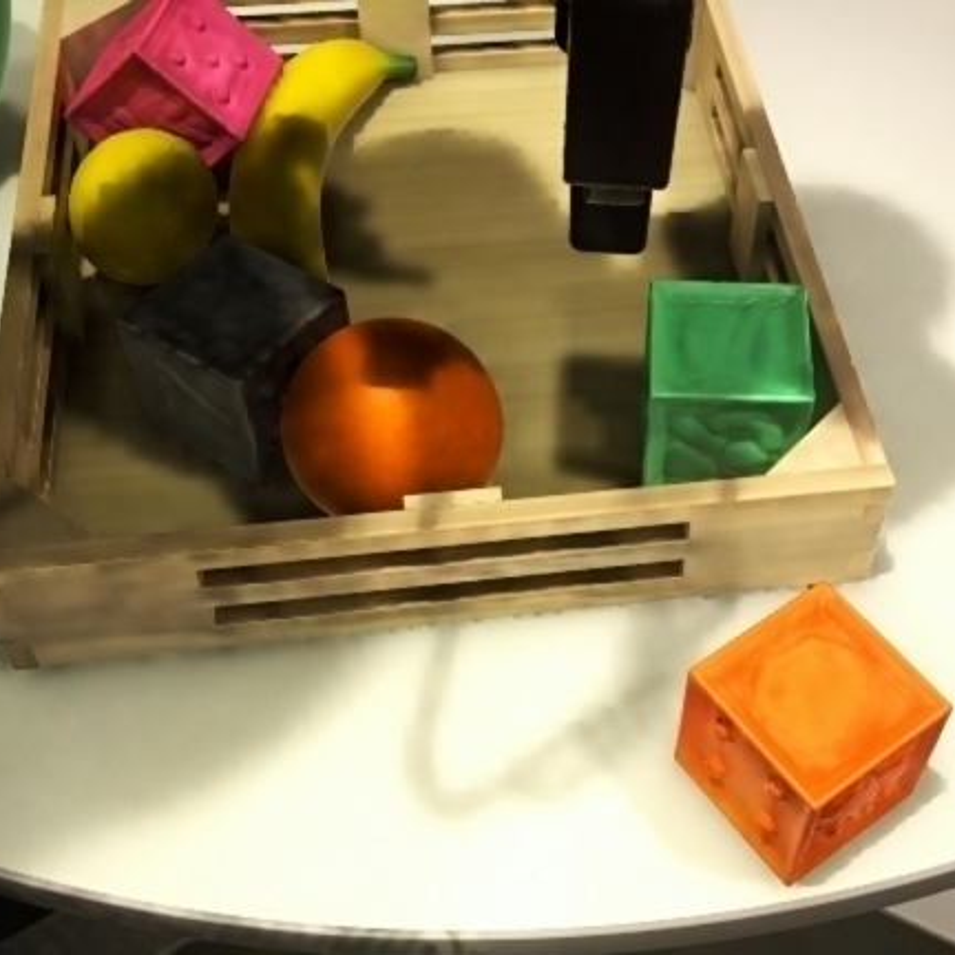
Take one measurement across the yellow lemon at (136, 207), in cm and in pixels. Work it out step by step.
True size ≈ 5.7 cm
Opposite edges: (80, 251), (201, 157)
Size in the image = √((201 - 80)² + (251 - 157)²) = 153 px
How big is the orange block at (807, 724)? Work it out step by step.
True size ≈ 7.4 cm
Opposite edges: (716, 805), (895, 649)
Size in the image = √((895 - 716)² + (805 - 649)²) = 237 px
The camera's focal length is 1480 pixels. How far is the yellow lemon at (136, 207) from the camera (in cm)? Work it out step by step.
Distance from the camera = focal length · true size / size in the image = 1480 · 5.7 / 153 = 55.1 cm
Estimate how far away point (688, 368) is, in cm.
49.2
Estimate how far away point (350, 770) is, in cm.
45.6
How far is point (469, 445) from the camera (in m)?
0.472
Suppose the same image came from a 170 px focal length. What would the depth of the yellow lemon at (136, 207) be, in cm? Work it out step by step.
Distance from the camera = focal length · true size / size in the image = 170 · 5.7 / 153 = 6.3 cm
